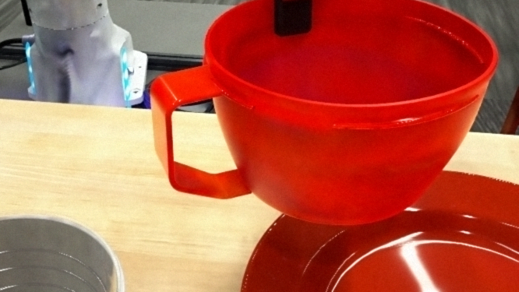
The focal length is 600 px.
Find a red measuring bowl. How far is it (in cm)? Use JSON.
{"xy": [317, 112], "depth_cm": 24.0}
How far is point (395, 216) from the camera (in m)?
0.405
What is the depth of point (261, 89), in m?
0.249
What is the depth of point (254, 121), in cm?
26.2
